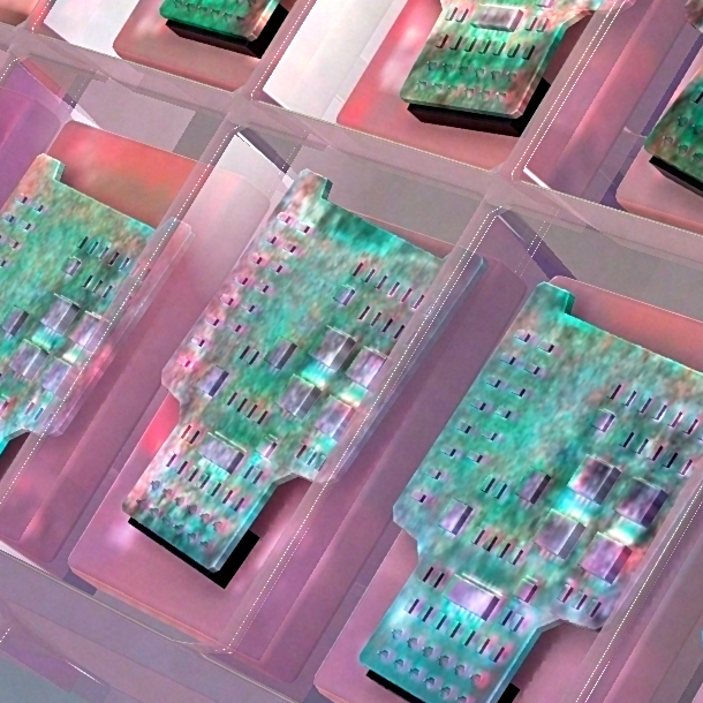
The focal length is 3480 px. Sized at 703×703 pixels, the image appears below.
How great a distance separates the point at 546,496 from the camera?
538 millimetres

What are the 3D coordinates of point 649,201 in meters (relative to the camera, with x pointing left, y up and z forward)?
(-0.049, 0.025, 0.569)

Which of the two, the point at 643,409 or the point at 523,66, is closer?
the point at 643,409

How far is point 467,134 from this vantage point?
23.71 inches

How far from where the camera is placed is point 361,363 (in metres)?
0.577

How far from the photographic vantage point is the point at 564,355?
1.809 feet

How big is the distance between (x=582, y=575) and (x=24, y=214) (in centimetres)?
17.7

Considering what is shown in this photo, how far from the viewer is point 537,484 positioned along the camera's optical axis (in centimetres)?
53.9

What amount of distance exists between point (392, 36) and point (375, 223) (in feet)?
0.134

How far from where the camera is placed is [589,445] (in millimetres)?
538

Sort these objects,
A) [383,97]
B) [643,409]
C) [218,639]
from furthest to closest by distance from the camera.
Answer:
[383,97] > [218,639] > [643,409]

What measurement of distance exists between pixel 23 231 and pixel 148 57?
43mm

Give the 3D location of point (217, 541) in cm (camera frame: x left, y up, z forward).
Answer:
(2.2, -3.2, 58.1)

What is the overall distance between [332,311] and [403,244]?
0.017m

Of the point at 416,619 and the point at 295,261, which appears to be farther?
the point at 295,261

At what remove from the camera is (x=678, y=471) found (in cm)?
52.3

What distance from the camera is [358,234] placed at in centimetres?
59.7

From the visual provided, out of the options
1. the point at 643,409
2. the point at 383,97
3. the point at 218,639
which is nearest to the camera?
the point at 643,409

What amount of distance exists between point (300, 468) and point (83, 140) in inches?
4.72

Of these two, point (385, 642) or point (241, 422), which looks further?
point (241, 422)

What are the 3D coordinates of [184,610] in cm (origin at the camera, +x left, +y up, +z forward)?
(2.8, -4.4, 58.7)

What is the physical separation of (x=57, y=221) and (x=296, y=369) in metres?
0.083

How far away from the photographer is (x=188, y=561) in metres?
0.585
